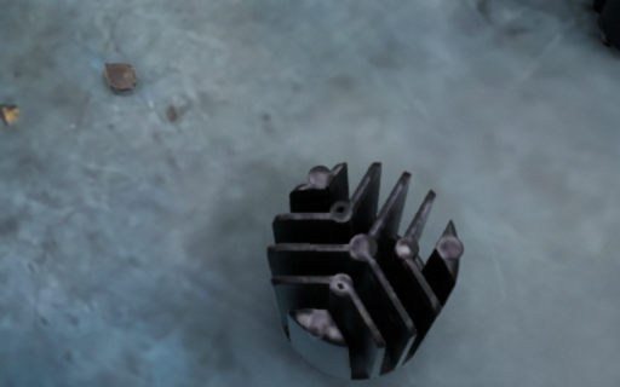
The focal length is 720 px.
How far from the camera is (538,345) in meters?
0.226

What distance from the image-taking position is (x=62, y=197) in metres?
0.247

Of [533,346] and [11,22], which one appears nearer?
[533,346]

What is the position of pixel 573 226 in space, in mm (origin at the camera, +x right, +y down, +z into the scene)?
(87, 11, 237)

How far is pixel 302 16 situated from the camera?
26.6 cm

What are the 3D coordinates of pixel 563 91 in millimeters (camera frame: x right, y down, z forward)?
(89, -36, 252)

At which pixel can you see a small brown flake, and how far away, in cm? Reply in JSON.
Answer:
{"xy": [115, 78], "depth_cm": 25.8}

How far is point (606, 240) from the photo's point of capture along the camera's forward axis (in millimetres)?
235

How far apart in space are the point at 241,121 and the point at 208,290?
6.1 cm

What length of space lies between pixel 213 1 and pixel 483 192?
122 millimetres

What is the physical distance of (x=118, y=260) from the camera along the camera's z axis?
0.785 ft

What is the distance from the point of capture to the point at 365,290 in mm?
185

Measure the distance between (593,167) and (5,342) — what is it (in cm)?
20.3

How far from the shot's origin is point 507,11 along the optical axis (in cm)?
26.3

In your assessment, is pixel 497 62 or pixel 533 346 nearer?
pixel 533 346

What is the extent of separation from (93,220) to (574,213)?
16.2 cm

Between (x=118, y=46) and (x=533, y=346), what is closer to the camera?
(x=533, y=346)

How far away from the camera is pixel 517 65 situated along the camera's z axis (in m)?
0.256
